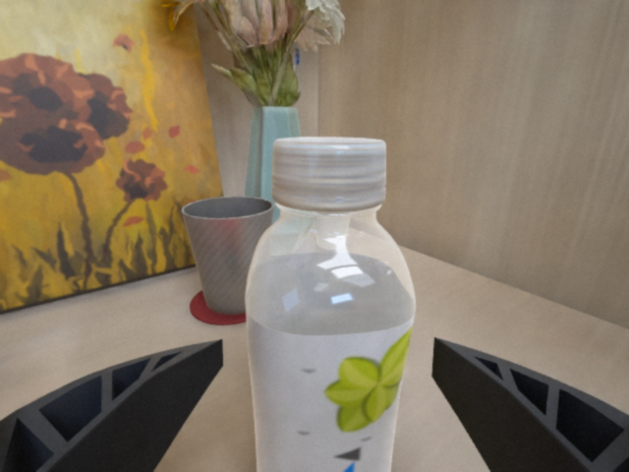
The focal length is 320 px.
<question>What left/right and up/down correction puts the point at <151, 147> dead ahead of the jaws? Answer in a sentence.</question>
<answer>It needs 211 millimeters to the left and 113 millimeters up.</answer>
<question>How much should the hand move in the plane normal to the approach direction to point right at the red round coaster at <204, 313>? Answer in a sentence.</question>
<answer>In gripper coordinates, pointing the fingers straight at the red round coaster at <204, 313> calls for a shift of 123 millimeters to the left and 62 millimeters down.</answer>
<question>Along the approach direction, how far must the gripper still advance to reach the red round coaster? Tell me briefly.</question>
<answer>Around 192 millimeters forward.</answer>
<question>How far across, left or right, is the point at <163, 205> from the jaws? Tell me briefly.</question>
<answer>203 millimeters to the left.</answer>
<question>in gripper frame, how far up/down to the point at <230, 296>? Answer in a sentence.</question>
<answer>For the arm to point straight at the point at <230, 296>, its up/down shift in gripper coordinates is 41 millimeters down.</answer>
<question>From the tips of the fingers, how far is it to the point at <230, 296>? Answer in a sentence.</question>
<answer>The fingertips are 208 millimeters from the point at <230, 296>.</answer>
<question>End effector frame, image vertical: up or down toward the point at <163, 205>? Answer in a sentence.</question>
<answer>Move up in the image.</answer>
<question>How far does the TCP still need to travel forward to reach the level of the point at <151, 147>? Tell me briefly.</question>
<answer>Something like 275 millimeters.</answer>
